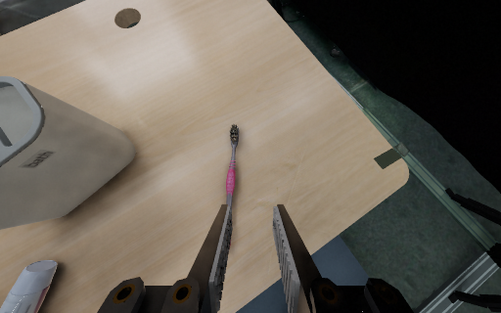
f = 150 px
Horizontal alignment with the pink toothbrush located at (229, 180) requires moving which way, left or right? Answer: Left
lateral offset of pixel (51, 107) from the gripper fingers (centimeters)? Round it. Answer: 19 centimeters to the left
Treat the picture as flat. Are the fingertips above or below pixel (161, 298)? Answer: Above
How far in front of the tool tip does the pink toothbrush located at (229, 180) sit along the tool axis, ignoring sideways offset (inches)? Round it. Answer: About 4 inches
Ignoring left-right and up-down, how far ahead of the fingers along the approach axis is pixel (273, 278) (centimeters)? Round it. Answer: About 5 centimeters
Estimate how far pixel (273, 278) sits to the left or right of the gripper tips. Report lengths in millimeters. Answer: 29 millimeters to the right
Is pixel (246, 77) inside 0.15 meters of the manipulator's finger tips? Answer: No
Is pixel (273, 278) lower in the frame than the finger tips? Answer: Yes
